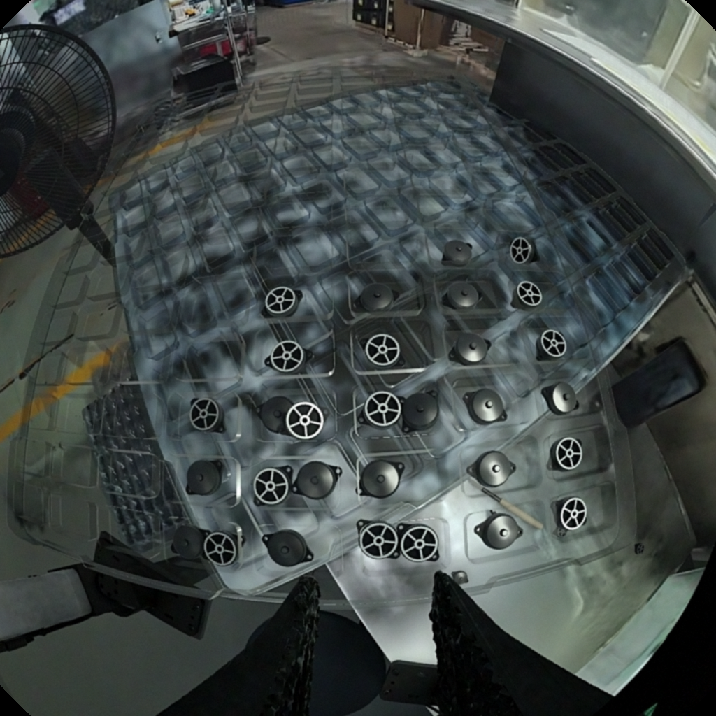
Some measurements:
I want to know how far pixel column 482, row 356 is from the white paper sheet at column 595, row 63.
around 28.3 centimetres
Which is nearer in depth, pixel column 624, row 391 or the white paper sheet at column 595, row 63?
the white paper sheet at column 595, row 63
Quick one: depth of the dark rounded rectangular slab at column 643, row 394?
around 37.1 centimetres
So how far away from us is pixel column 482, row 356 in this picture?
around 17.1 centimetres
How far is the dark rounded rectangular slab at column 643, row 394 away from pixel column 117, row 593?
around 75.0 centimetres
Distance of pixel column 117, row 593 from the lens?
around 24.7 centimetres
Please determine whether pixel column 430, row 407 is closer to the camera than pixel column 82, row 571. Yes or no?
yes
